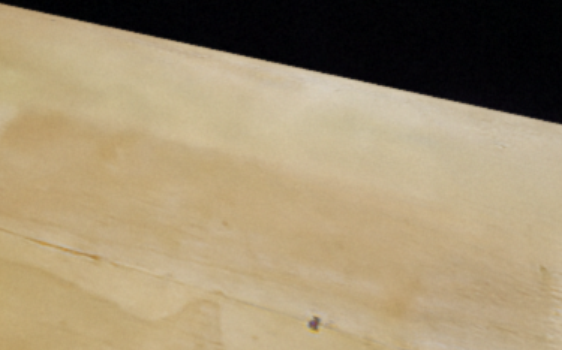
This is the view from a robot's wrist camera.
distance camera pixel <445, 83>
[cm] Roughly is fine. 72 centimeters or so.
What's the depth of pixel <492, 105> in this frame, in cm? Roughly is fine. Roughly 71 centimeters from the viewpoint.
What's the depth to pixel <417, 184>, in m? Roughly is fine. I'd estimate 0.38 meters.
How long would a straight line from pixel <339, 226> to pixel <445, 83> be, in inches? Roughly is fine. Just about 15 inches.
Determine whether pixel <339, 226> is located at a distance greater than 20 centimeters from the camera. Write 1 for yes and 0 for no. 1
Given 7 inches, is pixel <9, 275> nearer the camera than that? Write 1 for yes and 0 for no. 0
